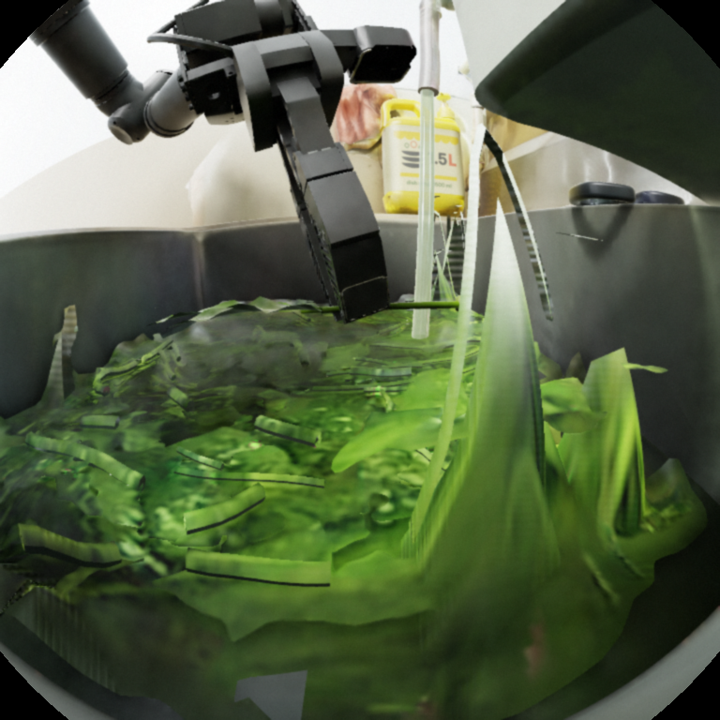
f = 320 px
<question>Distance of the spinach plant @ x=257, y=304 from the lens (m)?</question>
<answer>0.170 m</answer>
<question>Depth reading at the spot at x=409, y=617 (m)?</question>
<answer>0.065 m</answer>
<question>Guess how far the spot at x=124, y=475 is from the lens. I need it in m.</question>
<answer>0.094 m</answer>
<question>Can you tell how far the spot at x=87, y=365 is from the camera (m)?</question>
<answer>0.213 m</answer>
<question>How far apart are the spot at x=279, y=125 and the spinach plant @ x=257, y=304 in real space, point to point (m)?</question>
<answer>0.107 m</answer>
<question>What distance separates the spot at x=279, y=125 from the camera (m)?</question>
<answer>0.144 m</answer>
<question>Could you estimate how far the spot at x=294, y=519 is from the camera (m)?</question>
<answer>0.097 m</answer>
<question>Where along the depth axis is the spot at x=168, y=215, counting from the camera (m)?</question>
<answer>0.525 m</answer>
